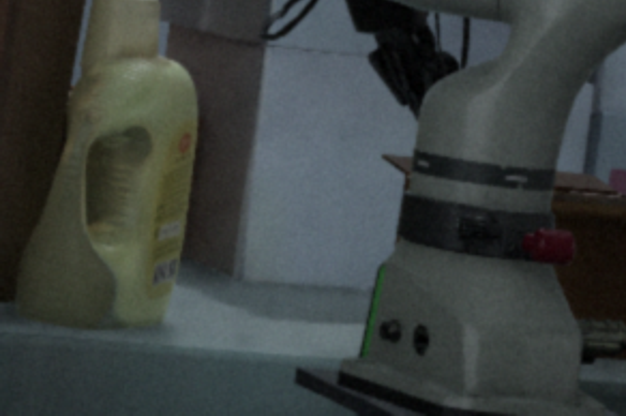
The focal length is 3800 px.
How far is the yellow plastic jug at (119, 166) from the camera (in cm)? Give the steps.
True size ≈ 22.5 cm
Edges: (84, 329), (144, 58)
Apparent size = sqrt((144 - 84)^2 + (329 - 58)^2) = 278 px
Depth = focal length * true size / apparent size = 3800 * 22.5 / 278 = 307.6 cm
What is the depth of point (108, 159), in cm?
306.1
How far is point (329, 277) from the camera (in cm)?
354.4
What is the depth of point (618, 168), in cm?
367.9
